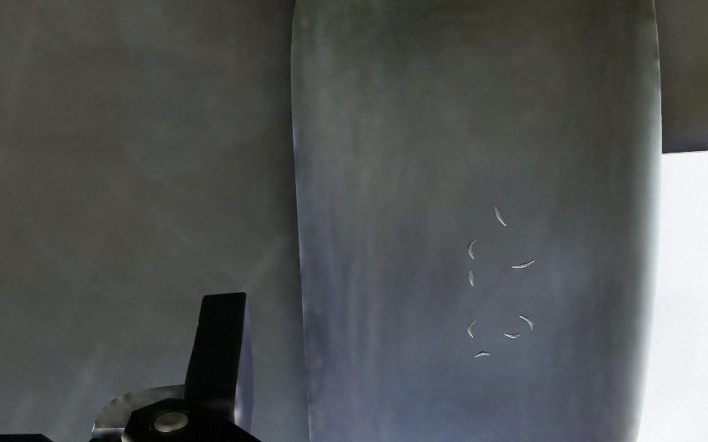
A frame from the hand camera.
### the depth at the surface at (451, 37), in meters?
Roughly 0.165 meters.

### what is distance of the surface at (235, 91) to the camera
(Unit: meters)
Roughly 0.213 meters.

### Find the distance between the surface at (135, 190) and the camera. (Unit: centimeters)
Roughly 22.0 centimeters.

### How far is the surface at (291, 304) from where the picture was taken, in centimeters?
Roughly 23.2 centimeters.

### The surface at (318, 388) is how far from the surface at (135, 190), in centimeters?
Roughly 6.6 centimeters.

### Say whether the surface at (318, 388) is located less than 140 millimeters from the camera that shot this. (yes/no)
No.

